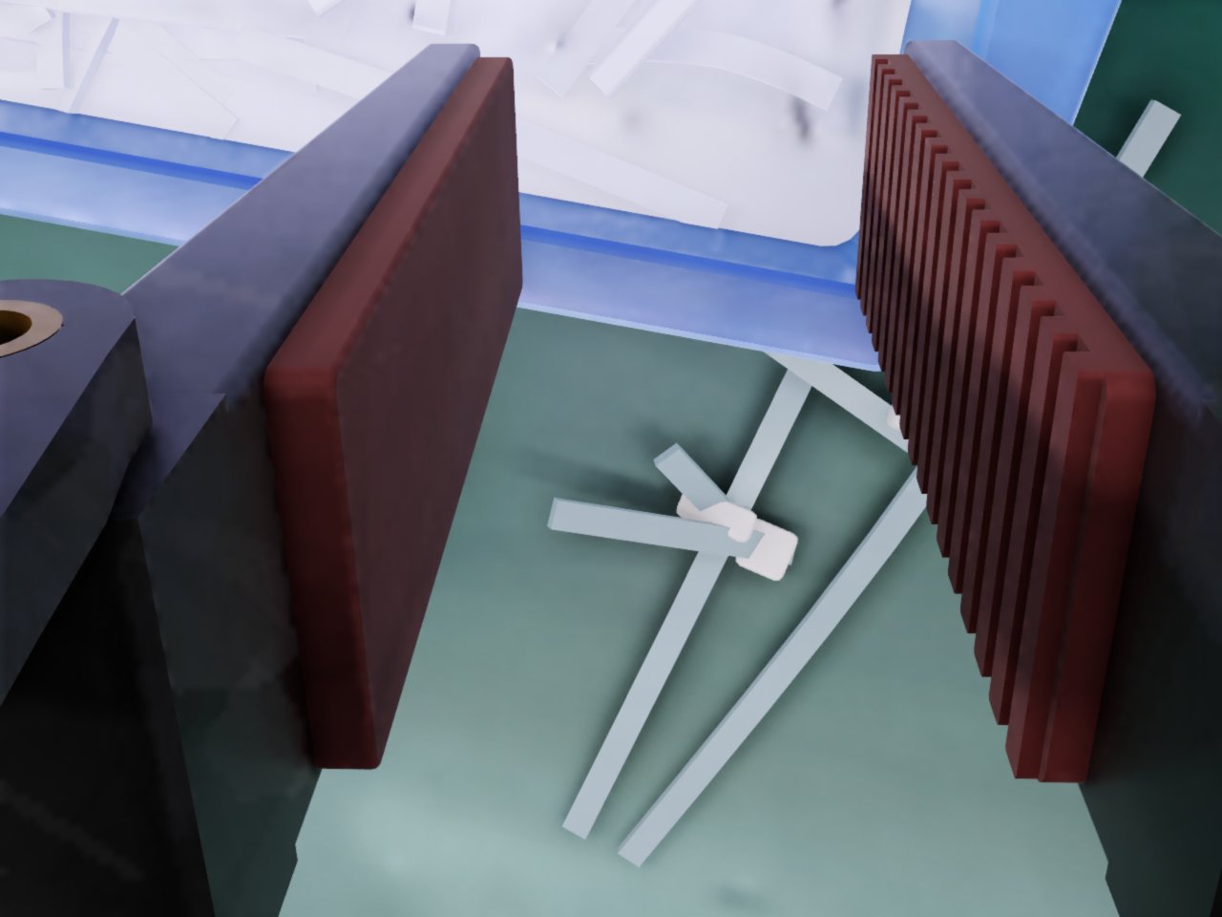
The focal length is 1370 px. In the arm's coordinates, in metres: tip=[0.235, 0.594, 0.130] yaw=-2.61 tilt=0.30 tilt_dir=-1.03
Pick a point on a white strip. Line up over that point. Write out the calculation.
White strip: at (775, 674)
Going straight down, the gripper lands at: (686, 192)
Gap right in the picture ≈ 0.016 m
Gap up in the picture ≈ -0.080 m
Picture right, in the arm's axes = (cos(yaw), sin(yaw)) = (cos(-2.61), sin(-2.61)) = (-0.862, -0.507)
Picture up, in the arm's axes = (-sin(yaw), cos(yaw)) = (0.507, -0.862)
Move = gap right × picture right + gap up × picture up = 0.016 × (-0.862, -0.507) + (-0.080) × (0.507, -0.862) = (-0.054, 0.061) m
New position = tip + move = (0.235, 0.594) + (-0.054, 0.061) = (0.181, 0.655) m
Length of the move = √((-0.054)² + 0.061²) = 0.081 m
Lined up already (within 0.02 m)? 0.081 ≥ 0.02, so no
